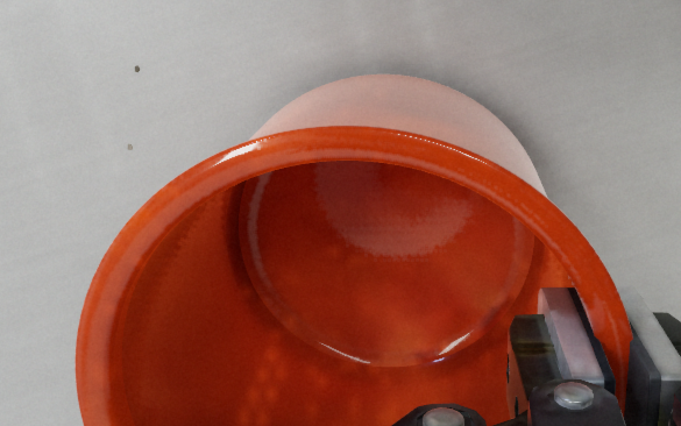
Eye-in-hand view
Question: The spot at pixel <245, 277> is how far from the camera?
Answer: Estimated at 0.224 m.

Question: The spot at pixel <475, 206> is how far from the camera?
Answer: Estimated at 0.213 m.

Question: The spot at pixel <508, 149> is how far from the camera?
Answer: Estimated at 0.177 m.

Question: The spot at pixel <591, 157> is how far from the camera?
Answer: Estimated at 0.212 m.

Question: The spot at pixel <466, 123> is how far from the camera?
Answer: Estimated at 0.173 m.

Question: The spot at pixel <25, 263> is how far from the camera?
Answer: Estimated at 0.240 m.

